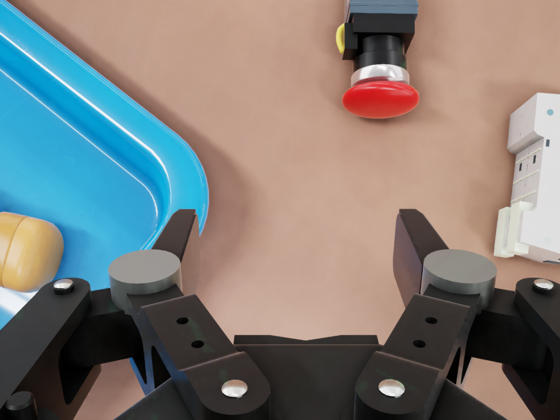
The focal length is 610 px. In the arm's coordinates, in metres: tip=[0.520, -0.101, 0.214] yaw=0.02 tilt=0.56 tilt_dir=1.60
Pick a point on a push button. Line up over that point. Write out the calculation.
Push button: at (391, 28)
Going straight down, the gripper lands at: (292, 257)
Error right in the image ≈ 0.050 m
Error up in the image ≈ 0.111 m
Image right, in the arm's axes = (cos(yaw), sin(yaw)) = (cos(0.02), sin(0.02)) = (1.000, 0.020)
Image up, in the arm's axes = (-sin(yaw), cos(yaw)) = (-0.020, 1.000)
Move = error right × image right + error up × image up = 0.050 × (1.000, 0.020) + 0.111 × (-0.020, 1.000) = (0.048, 0.112) m
New position = tip + move = (0.520, -0.101) + (0.048, 0.112) = (0.568, 0.011) m
Length of the move = √(0.048² + 0.112²) = 0.122 m
Already lined up (within 0.02 m)? 0.122 ≥ 0.02, so no
